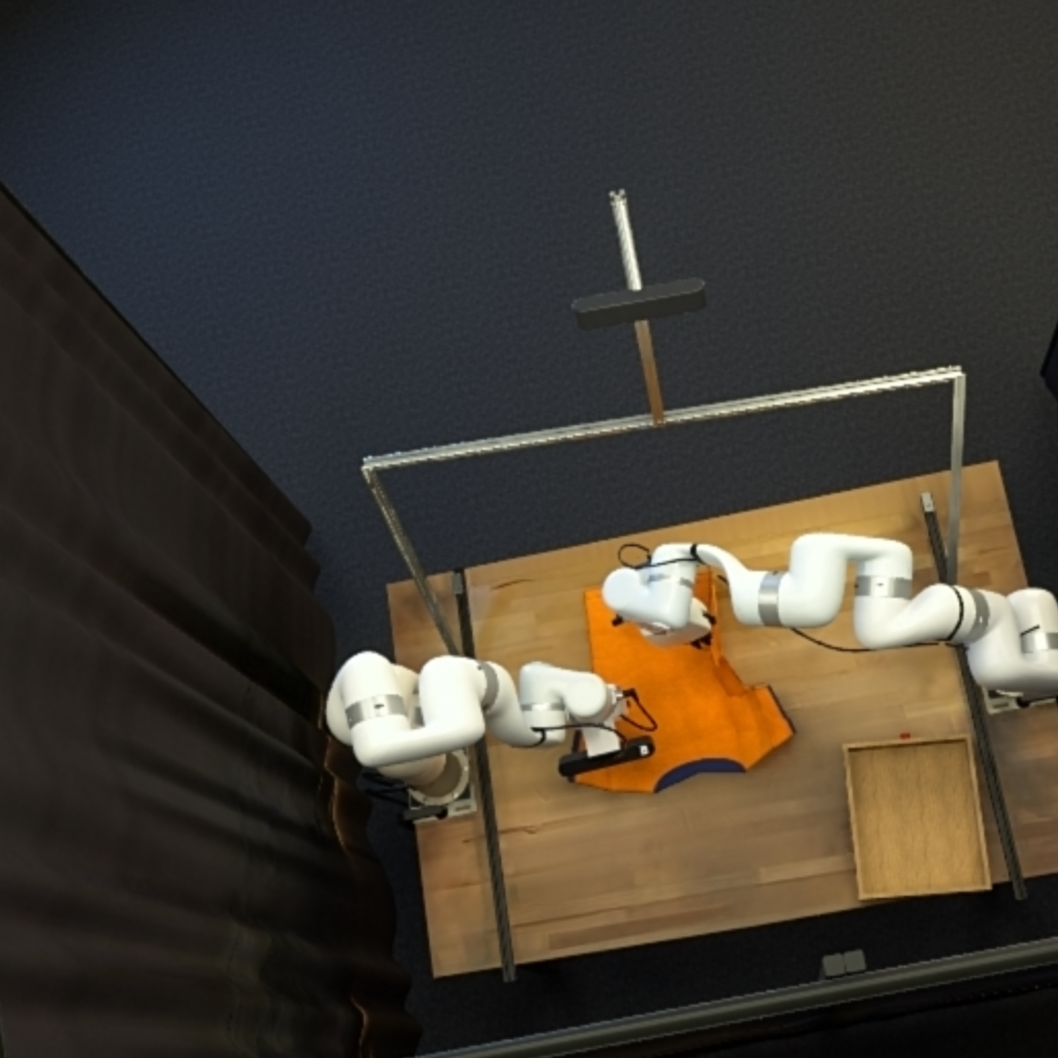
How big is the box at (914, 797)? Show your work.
Real span ≈ 29.0 cm
Endpoints: (907, 733), (925, 895)
Apparent span = √((925 - 907)² + (895 - 733)²) = 163 px
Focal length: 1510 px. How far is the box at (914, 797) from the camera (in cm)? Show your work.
Distance from the camera = focal length × real span / apparent span = 1510 × 29.0 / 163 = 268.7 cm
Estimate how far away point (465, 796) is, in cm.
282.8
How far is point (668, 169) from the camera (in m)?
4.109
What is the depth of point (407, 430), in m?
3.961
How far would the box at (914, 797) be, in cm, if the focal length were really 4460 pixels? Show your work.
Distance from the camera = focal length × real span / apparent span = 4460 × 29.0 / 163 = 793.5 cm
